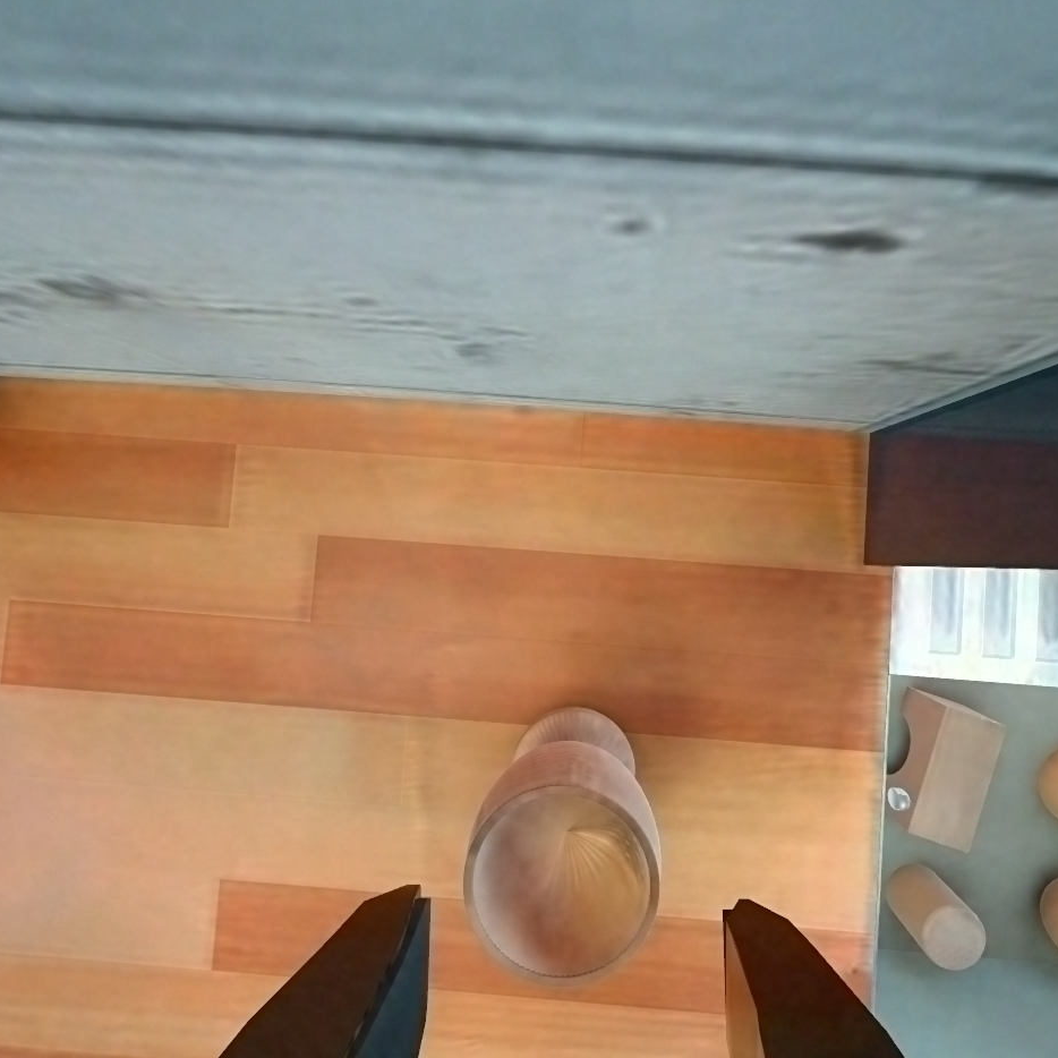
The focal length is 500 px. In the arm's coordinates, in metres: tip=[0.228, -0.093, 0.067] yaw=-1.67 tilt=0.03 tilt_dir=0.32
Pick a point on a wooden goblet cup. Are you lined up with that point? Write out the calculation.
Wooden goblet cup: at (537, 895)
Where the gripper would land: (582, 819)
Offset right in the picture ≈ -0.011 m
Offset up in the picture ≈ -0.015 m
Picture right, in the arm's axes = (cos(yaw), sin(yaw)) = (cos(-1.67), sin(-1.67)) = (-0.099, -0.995)
Picture up, in the arm's axes = (-sin(yaw), cos(yaw)) = (0.995, -0.099)
Move = offset right · picture right + offset up · picture up = -0.011 · (-0.099, -0.995) + (-0.015) · (0.995, -0.099) = (-0.014, 0.012) m
Goal = tip + move = (0.228, -0.093) + (-0.014, 0.012) = (0.214, -0.081) m
Distance to move = √((-0.014)² + 0.012²) = 0.018 m
Lined up (within 0.02 m)? 0.018 < 0.02, so yes
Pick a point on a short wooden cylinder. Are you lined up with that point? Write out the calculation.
Short wooden cylinder: at (924, 915)
Where the gripper would land: (582, 819)
Offset right in the picture ≈ 0.154 m
Offset up in the picture ≈ -0.098 m
Picture right, in the arm's axes = (cos(yaw), sin(yaw)) = (cos(-1.67), sin(-1.67)) = (-0.099, -0.995)
Picture up, in the arm's axes = (-sin(yaw), cos(yaw)) = (0.995, -0.099)
Move = offset right · picture right + offset up · picture up = 0.154 · (-0.099, -0.995) + (-0.098) · (0.995, -0.099) = (-0.113, -0.144) m
Goal = tip + move = (0.228, -0.093) + (-0.113, -0.144) = (0.115, -0.237) m
Distance to move = √((-0.113)² + (-0.144)²) = 0.183 m
Lined up (within 0.02 m)? 0.183 ≥ 0.02, so no
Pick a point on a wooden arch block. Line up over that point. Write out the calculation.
Wooden arch block: at (944, 759)
Where the gripper would land: (582, 819)
Offset right in the picture ≈ 0.163 m
Offset up in the picture ≈ -0.026 m (measured parallel to the ground, though from here the point appears above the landing spot)
Picture right, in the arm's axes = (cos(yaw), sin(yaw)) = (cos(-1.67), sin(-1.67)) = (-0.099, -0.995)
Picture up, in the arm's axes = (-sin(yaw), cos(yaw)) = (0.995, -0.099)
Move = offset right · picture right + offset up · picture up = 0.163 · (-0.099, -0.995) + (-0.026) · (0.995, -0.099) = (-0.042, -0.160) m
Goal = tip + move = (0.228, -0.093) + (-0.042, -0.160) = (0.186, -0.253) m
Distance to move = √((-0.042)² + (-0.160)²) = 0.165 m
Lined up before moving (within 0.02 m)? 0.165 ≥ 0.02, so no
